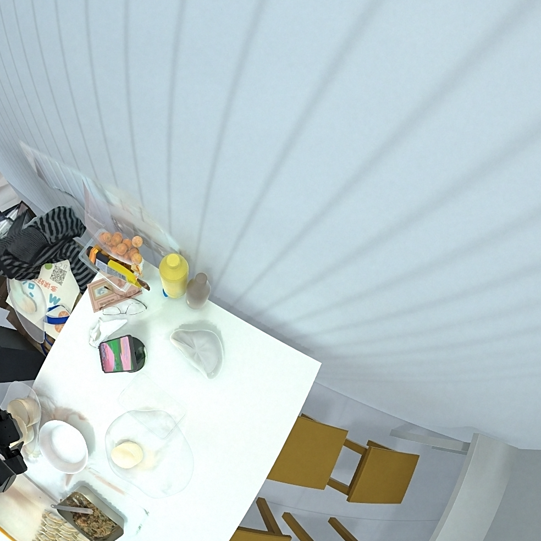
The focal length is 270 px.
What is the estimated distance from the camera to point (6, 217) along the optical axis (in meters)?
0.577

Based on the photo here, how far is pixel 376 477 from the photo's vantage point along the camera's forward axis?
38.84 inches

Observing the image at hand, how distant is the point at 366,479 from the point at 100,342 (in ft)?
4.107

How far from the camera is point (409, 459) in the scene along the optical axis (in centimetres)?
106.3

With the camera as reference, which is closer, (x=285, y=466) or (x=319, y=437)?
(x=285, y=466)

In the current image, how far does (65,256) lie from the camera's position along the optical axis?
706mm

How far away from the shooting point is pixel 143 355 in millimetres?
637

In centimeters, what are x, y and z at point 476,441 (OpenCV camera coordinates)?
(103.0, 85.4, 89.8)

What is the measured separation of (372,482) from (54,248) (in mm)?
1622

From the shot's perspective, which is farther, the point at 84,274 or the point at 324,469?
the point at 324,469

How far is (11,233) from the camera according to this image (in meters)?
0.560

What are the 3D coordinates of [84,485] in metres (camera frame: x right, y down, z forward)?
(-0.505, 0.587, 0.455)

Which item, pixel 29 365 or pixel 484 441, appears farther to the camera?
pixel 484 441

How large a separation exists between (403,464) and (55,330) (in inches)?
64.97

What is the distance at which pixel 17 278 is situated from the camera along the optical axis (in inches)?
24.25

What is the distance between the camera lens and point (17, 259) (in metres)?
0.572

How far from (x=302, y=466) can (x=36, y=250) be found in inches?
49.20

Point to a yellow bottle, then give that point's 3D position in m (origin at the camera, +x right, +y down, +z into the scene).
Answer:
(175,283), at (-0.208, 0.030, 0.575)
